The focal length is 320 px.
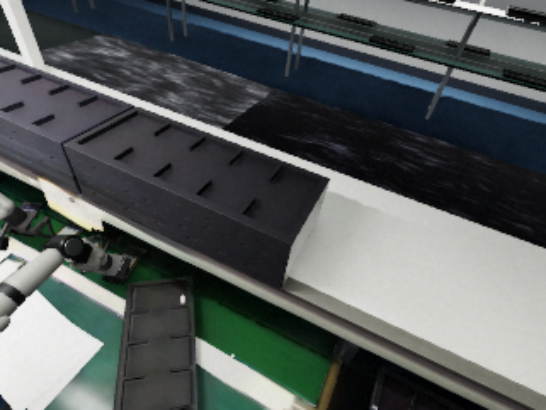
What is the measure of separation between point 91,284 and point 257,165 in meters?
0.76

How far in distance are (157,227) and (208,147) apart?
0.660 ft

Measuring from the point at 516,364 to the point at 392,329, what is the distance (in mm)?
216

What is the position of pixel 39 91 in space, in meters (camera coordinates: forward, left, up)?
(0.779, 0.569, 0.273)

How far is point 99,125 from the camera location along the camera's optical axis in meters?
0.69

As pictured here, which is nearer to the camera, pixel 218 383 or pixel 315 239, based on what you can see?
pixel 315 239

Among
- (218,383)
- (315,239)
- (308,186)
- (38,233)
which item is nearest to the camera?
(308,186)

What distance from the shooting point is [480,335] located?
1.875 feet

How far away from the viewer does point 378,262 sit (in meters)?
0.67

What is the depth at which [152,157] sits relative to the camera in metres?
0.64

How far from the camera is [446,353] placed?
540 mm

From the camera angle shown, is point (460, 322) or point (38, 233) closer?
point (460, 322)

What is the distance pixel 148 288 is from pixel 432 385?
92.3cm

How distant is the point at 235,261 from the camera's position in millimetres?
599

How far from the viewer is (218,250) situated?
60.4 cm

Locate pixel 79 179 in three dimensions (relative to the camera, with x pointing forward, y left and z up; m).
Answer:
(0.674, 0.413, 0.051)

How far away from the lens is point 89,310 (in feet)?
3.18

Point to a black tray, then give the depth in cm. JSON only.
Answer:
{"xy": [167, 303], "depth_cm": 98.9}
